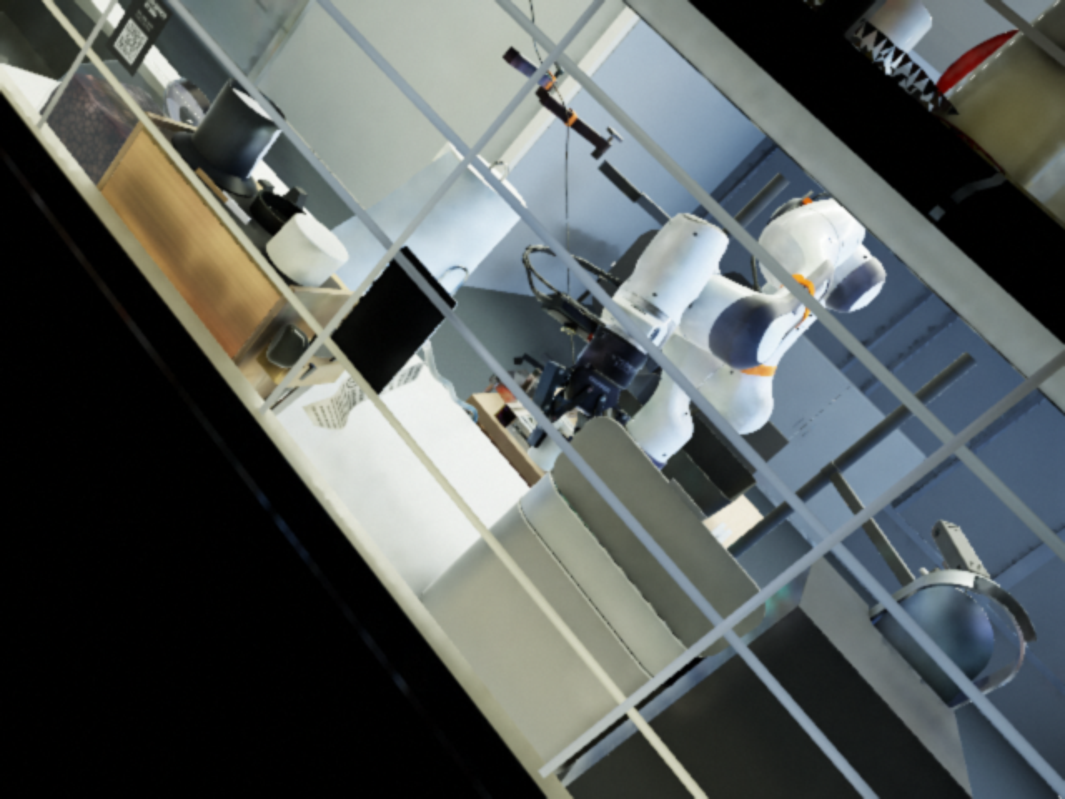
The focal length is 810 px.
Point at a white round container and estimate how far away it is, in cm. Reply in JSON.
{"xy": [305, 265], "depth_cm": 77.9}
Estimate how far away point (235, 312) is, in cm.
79.2
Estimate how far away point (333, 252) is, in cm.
79.3
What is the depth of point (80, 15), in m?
1.53
